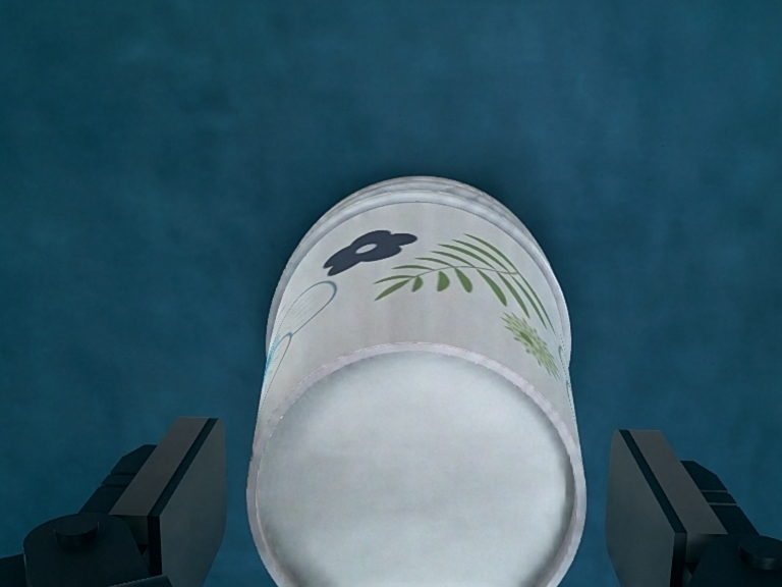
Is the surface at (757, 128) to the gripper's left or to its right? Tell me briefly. Right, that's it.
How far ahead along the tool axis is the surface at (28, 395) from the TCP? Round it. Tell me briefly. Roughly 9 cm ahead of the tips.
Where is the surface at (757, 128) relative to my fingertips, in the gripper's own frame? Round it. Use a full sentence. Move the gripper 8 cm to the right, 5 cm up and 9 cm forward.
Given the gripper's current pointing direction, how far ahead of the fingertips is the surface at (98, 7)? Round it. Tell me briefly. Approx. 9 cm.
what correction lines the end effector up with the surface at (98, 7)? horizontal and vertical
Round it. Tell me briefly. 8 cm to the left and 8 cm up, roughly.
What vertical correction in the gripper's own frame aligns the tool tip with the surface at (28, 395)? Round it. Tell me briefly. It's 2 cm down in the gripper's frame.
